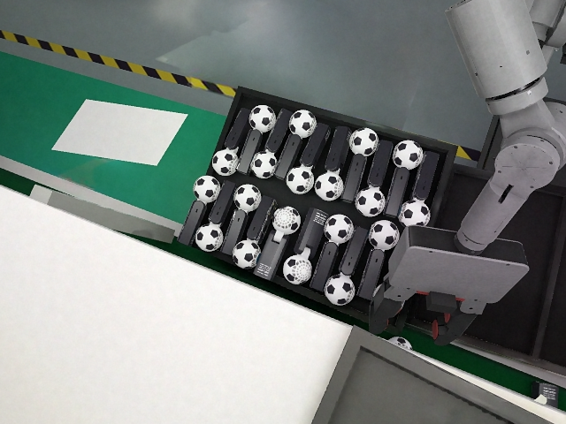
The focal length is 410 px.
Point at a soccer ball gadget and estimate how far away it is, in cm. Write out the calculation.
Pixel: (325, 191)
Opposite edges: (326, 200), (338, 126)
Apparent size = sqrt((338 - 326)**2 + (200 - 126)**2) = 75 px
Physical size ~ 17.8 cm
Depth = focal length * physical size / apparent size = 410 * 17.8 / 75 = 97.3 cm
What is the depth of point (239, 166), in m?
0.990
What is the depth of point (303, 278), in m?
0.901
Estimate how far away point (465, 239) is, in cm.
57.3
